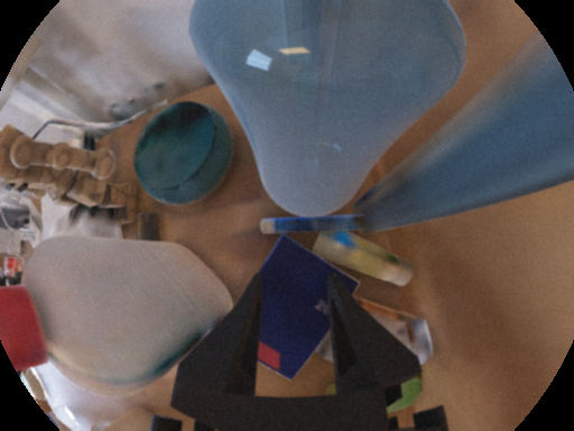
[request] Range to the yellow small tube at (367, 259) in millimeters? Answer in JSON.
[reply] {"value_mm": 139}
[request] Range to the spot at pixel (147, 232) in millimeters? Answer in JSON.
[reply] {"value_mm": 170}
[request] Range to the spot at pixel (113, 188) in millimeters? Answer in JSON.
[reply] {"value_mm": 146}
[request] Range to the spot at pixel (395, 273) in millimeters? Answer in JSON.
[reply] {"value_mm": 137}
